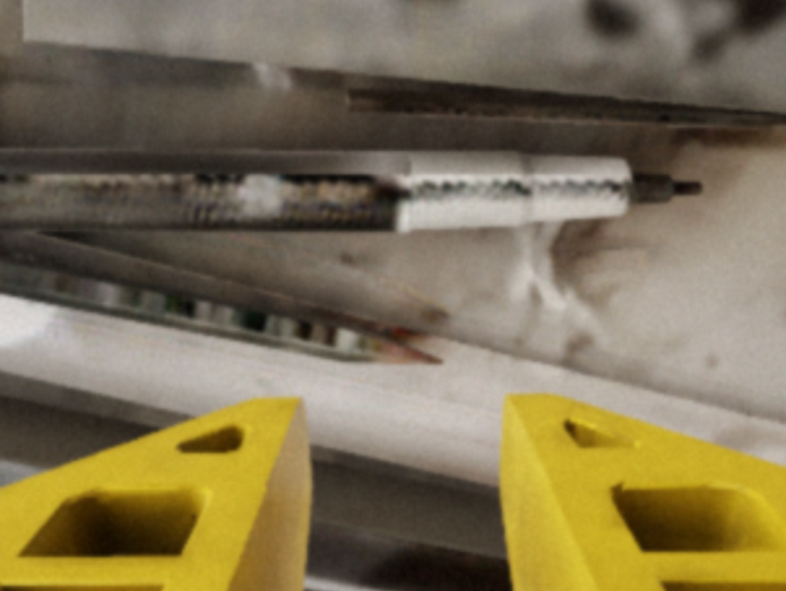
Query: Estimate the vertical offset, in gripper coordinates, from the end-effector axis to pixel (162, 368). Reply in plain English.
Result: The TCP, moving up or down in the gripper's own frame to center on pixel (162, 368), needs to go 45 mm down.
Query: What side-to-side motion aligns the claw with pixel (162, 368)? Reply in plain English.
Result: The lateral offset of pixel (162, 368) from the gripper fingertips is 43 mm to the left.
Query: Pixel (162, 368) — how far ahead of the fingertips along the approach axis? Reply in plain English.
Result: Projected onto the approach axis, the distance from the fingertips to pixel (162, 368) comes to 62 mm.
